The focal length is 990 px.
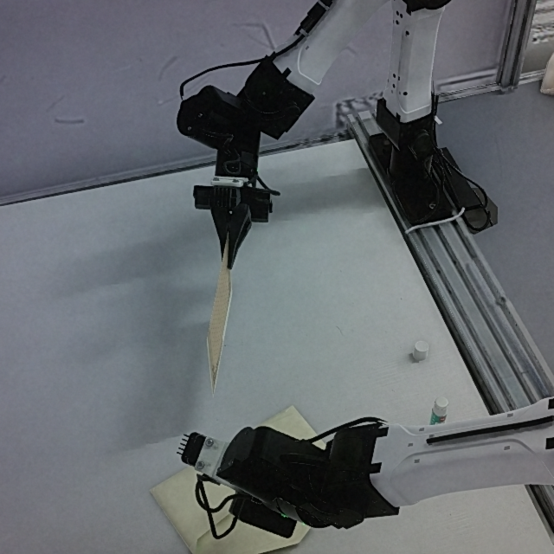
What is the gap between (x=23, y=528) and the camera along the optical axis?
1206 millimetres

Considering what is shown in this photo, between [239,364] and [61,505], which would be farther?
[239,364]

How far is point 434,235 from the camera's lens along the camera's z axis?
1500 mm

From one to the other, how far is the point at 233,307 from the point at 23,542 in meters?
0.437

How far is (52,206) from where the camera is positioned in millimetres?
1566

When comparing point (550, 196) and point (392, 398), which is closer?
point (392, 398)

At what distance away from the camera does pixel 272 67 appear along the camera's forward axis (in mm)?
1294

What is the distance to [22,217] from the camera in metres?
1.551

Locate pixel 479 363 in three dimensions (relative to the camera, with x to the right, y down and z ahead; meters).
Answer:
(0.277, 0.117, 1.344)

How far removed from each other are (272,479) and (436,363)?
479mm

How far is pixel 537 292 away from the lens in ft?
4.734

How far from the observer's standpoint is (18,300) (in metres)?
1.441

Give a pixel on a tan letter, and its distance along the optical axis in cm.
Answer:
[215, 331], 124.3 cm

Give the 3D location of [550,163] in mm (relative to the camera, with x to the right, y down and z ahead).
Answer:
(449, -187, 1621)

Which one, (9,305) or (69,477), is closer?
(69,477)

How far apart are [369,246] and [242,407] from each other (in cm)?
34.5

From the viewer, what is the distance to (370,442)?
909 millimetres

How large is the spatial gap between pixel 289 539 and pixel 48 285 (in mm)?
542
